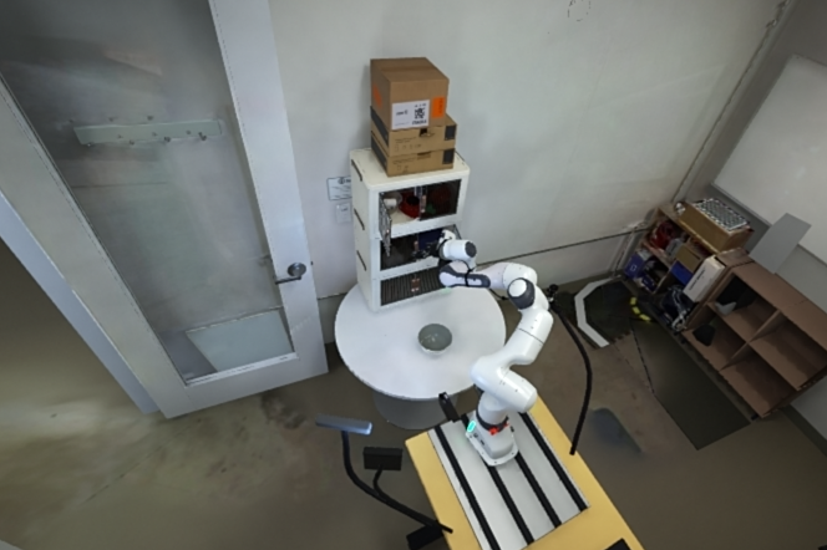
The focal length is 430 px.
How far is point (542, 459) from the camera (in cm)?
168.8
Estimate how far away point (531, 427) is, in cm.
175.1
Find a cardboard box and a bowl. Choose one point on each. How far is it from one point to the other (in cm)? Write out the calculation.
Cardboard box: pixel (394, 81), depth ≈ 154.2 cm
Bowl: pixel (434, 332), depth ≈ 223.3 cm
Offset in the image plane ≈ 102.3 cm
Depth offset = 223.3 - 154.2 = 69.1 cm
Total distance = √(offset in the image plane² + depth offset²) = √(102.3² + 69.1²) = 123.5 cm
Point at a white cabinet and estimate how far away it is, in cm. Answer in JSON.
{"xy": [395, 274], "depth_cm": 216.8}
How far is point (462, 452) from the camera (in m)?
1.667
